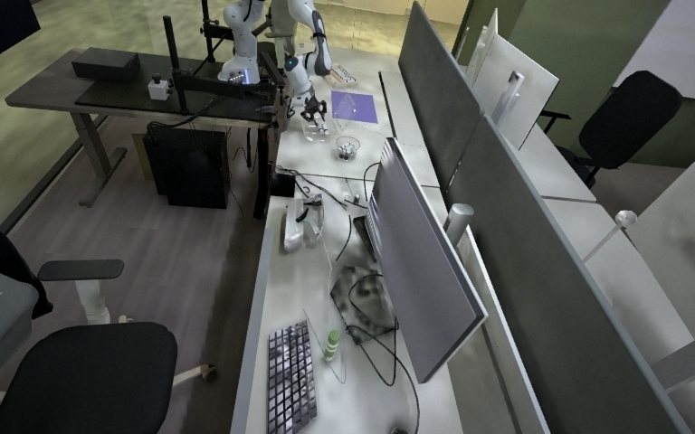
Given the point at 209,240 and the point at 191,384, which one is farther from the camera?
the point at 209,240

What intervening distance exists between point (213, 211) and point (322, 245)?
1285 mm

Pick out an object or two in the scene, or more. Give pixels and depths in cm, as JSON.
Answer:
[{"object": "monitor", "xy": [421, 297], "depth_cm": 87.6}, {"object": "grid-patterned rectangular panel", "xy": [293, 377], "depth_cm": 95.6}]

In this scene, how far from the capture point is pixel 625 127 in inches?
89.11

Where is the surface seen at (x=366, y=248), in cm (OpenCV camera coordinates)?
(7.2, 11.6, 133.9)

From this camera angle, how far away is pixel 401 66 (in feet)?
8.96

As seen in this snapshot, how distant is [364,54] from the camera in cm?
273.5

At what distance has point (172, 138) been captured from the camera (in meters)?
2.10

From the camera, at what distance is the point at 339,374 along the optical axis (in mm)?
1001

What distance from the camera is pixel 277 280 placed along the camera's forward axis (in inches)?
46.72

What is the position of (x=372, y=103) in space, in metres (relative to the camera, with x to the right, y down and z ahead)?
(0.150, -0.685, 2.184)

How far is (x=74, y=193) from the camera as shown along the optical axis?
7.430ft

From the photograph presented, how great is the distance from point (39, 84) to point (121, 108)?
463 mm

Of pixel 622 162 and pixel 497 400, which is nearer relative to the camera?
pixel 497 400

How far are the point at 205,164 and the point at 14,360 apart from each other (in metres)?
1.23

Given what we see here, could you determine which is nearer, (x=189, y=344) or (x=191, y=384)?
(x=191, y=384)

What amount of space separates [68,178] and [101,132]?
55.1 centimetres

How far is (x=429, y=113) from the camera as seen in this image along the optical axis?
2020mm
